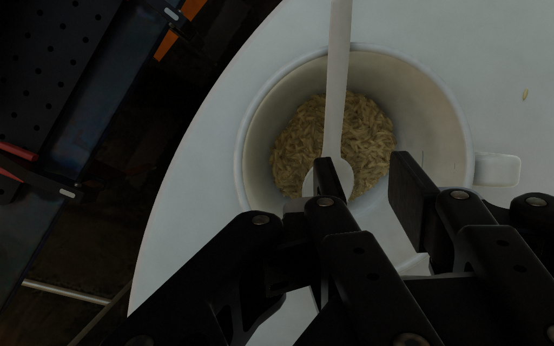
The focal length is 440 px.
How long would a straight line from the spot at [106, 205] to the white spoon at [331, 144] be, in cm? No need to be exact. Close to 125 cm.
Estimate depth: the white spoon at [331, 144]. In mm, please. About 242 mm from the camera.
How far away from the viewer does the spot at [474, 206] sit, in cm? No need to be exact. Maybe 12 cm.
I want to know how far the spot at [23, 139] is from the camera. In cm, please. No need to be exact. Estimated at 45 cm.
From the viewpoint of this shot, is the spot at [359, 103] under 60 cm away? yep
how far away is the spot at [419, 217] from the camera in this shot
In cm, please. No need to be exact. 14 cm or so.
